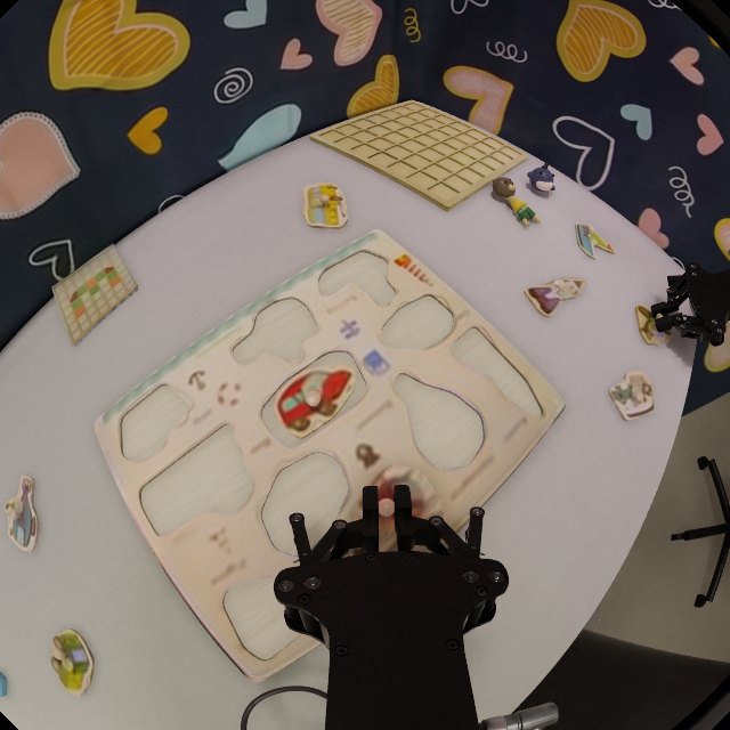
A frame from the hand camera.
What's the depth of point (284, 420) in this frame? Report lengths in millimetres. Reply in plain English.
Point (284, 420) is at a depth of 217 millimetres.
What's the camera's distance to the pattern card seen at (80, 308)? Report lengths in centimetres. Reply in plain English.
In this image, the depth of the pattern card seen at (80, 308) is roughly 25.1 centimetres.
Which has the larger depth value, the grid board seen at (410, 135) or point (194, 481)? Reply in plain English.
Of the grid board seen at (410, 135) and point (194, 481), the one with the larger depth is the grid board seen at (410, 135).
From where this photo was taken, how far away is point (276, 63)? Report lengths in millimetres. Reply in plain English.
From the lens, point (276, 63) is about 259 millimetres away.
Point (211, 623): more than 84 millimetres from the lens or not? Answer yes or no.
Yes
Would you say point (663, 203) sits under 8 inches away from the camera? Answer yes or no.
No
